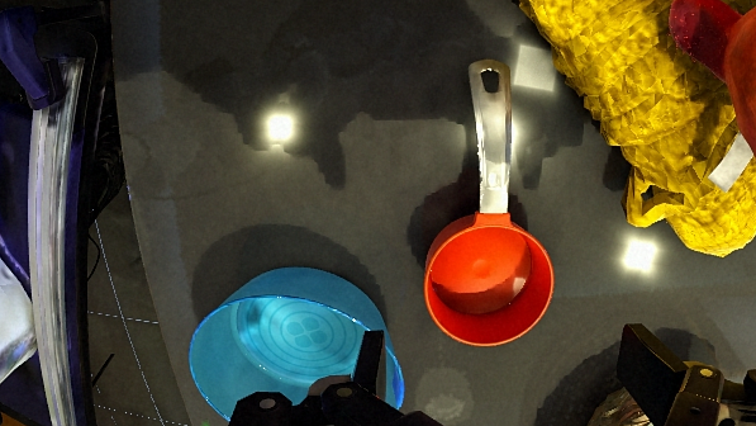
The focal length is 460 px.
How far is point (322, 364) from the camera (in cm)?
29.1
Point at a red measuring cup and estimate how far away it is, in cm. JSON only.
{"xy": [480, 297], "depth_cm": 24.9}
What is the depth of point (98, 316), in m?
1.461
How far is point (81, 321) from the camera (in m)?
0.405
